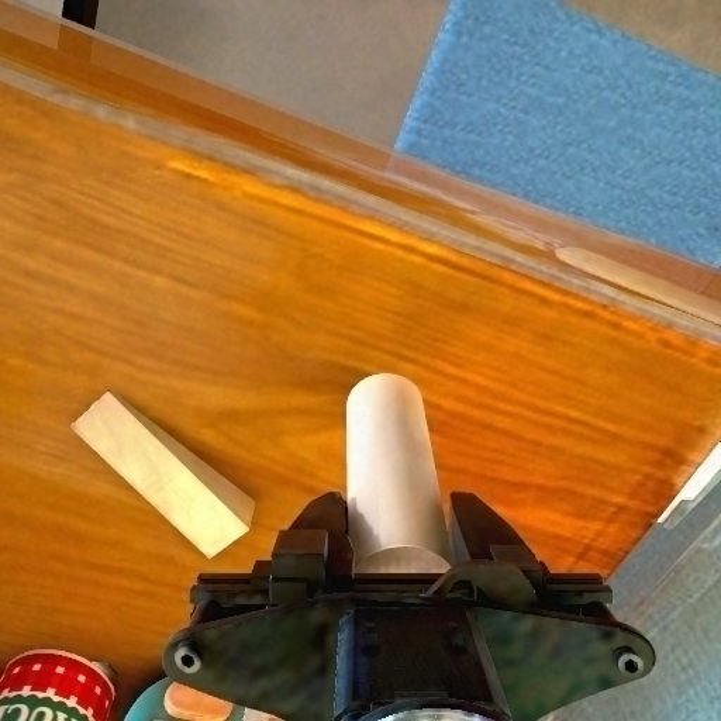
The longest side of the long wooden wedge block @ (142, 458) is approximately 92 millimetres.
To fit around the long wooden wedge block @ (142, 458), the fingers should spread 31 millimetres.
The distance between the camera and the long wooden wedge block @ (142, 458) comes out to 299 millimetres.
